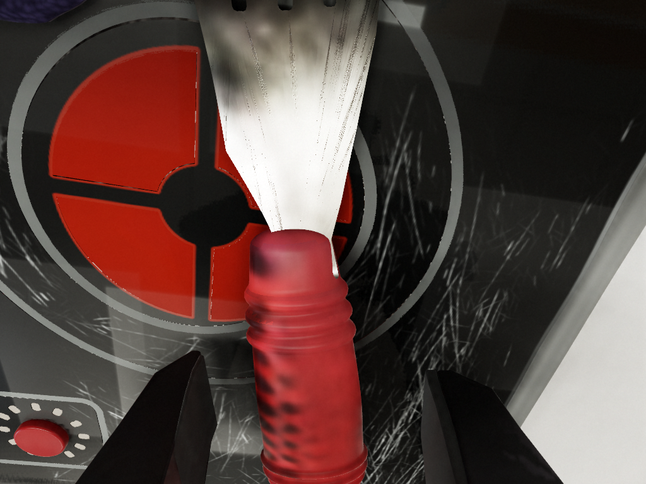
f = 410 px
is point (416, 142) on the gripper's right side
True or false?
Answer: True
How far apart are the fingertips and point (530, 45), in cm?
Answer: 7.4
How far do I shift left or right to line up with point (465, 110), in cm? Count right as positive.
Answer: 2.3
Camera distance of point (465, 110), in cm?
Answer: 6.5
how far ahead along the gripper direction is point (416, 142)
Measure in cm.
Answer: 0.6
